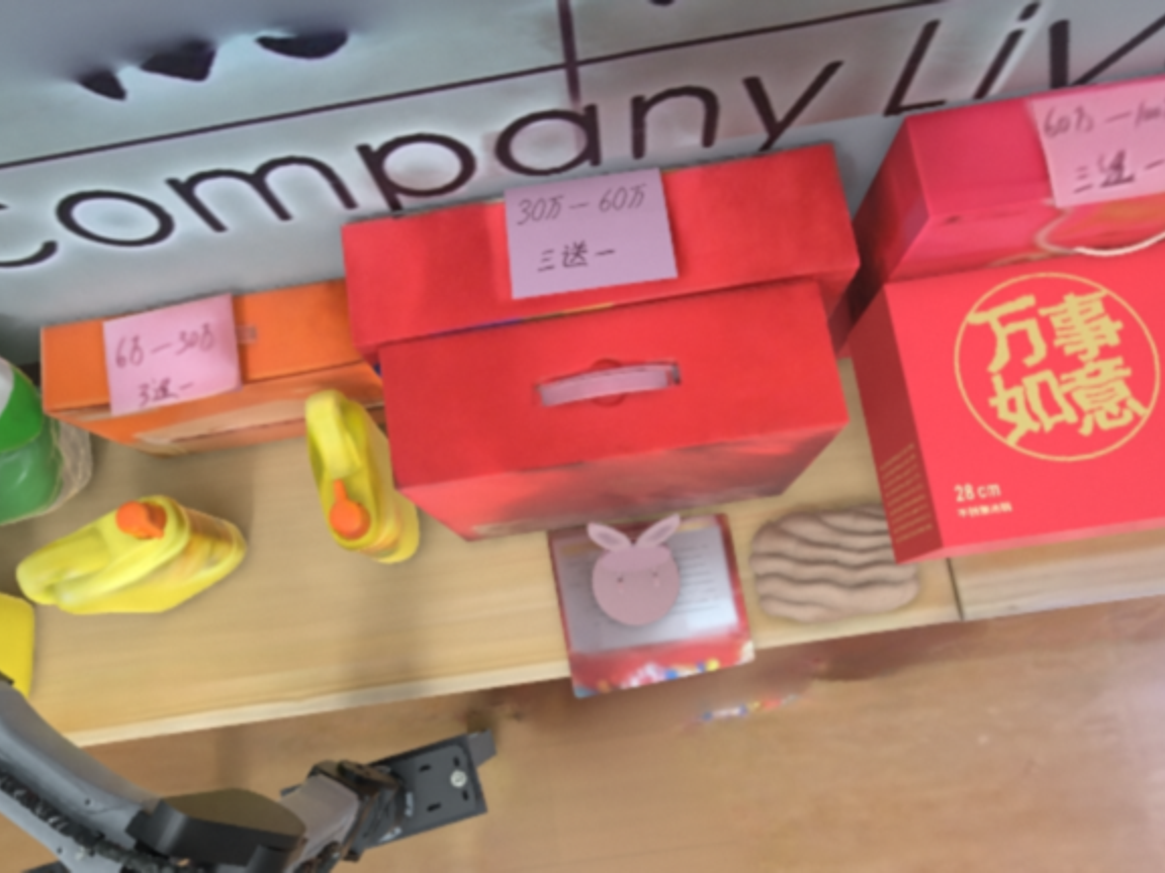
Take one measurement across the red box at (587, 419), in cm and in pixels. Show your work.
Actual size ≈ 35.4 cm
Opposite edges: (390, 450), (841, 380)
Apparent size = sqrt((841 - 390)^2 + (450 - 380)^2) = 456 px
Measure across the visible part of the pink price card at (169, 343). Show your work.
Actual size ≈ 9.1 cm
Opposite edges: (162, 309), (181, 402)
Apparent size = sqrt((181 - 162)^2 + (402 - 309)^2) = 95 px
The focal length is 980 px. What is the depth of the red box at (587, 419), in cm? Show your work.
Depth = focal length * actual size / apparent size = 980 * 35.4 / 456 = 76.1 cm
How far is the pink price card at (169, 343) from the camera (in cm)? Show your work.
Depth = focal length * actual size / apparent size = 980 * 9.1 / 95 = 93.9 cm
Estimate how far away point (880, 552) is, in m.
1.038
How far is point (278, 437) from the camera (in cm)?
113.5
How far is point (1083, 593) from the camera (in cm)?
104.0
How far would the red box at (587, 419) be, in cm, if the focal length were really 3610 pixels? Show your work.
Depth = focal length * actual size / apparent size = 3610 * 35.4 / 456 = 280.2 cm
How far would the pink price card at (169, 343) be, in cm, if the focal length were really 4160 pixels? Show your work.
Depth = focal length * actual size / apparent size = 4160 * 9.1 / 95 = 398.5 cm
